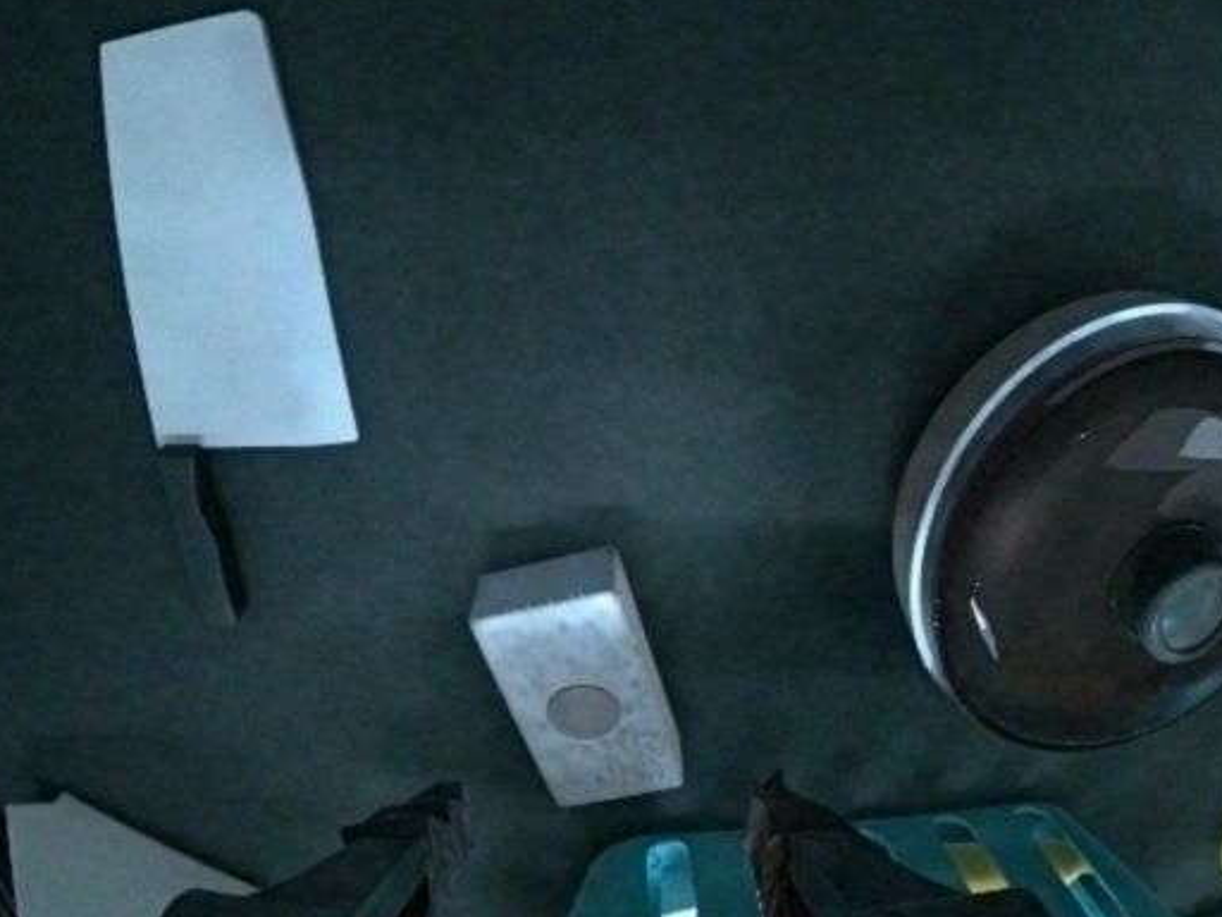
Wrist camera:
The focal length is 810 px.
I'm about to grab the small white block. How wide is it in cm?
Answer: About 3.9 centimetres.
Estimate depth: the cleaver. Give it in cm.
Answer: About 16.4 centimetres.
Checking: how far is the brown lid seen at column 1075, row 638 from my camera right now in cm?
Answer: About 16.3 centimetres.
